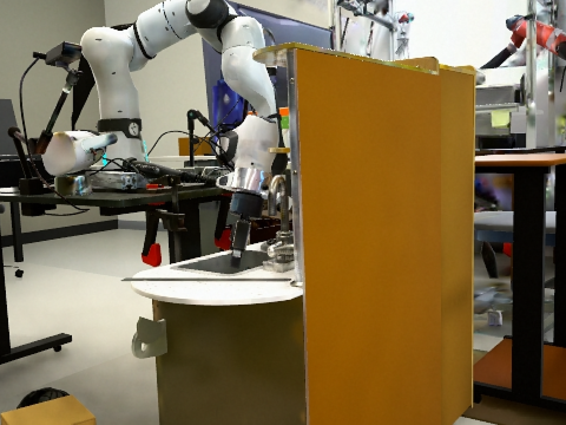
Query: depth from camera for the faucet at x=284, y=217
Options: 43.2 ft | 9.0 ft | 19.7 ft | 4.1 ft
Result: 4.1 ft
Query: Distance from camera: which is greater, the spot at pixel x=432, y=303 or the spot at pixel x=384, y=83?
Options: the spot at pixel x=432, y=303 | the spot at pixel x=384, y=83
Result: the spot at pixel x=432, y=303
Query: hey which is further back, the spot at pixel x=131, y=404 or the spot at pixel x=250, y=423
Options: the spot at pixel x=131, y=404 | the spot at pixel x=250, y=423
Result: the spot at pixel x=131, y=404
Query: Need the farther of the spot at pixel x=105, y=191 and the spot at pixel x=264, y=188 from the camera.
Options: the spot at pixel x=105, y=191 | the spot at pixel x=264, y=188
Result: the spot at pixel x=105, y=191
Query: Tell me the distance from the viewpoint to the spot at pixel x=254, y=253.
Options: 4.8 ft | 0.8 ft | 1.4 ft | 2.6 ft
Result: 4.8 ft
Query: Please give distance of the faucet at x=284, y=217 from the spot at pixel x=105, y=191.
Options: 4.0 ft | 2.0 ft | 2.8 ft
Result: 2.0 ft
